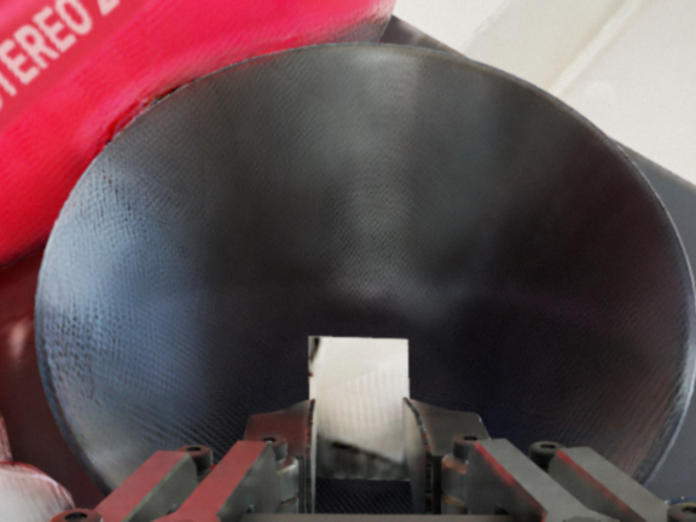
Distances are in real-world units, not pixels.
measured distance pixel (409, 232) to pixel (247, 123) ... 0.060 metres
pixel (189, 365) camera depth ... 0.277 metres
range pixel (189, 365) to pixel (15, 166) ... 0.072 metres
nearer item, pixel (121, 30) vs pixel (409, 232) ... Pixel (121, 30)
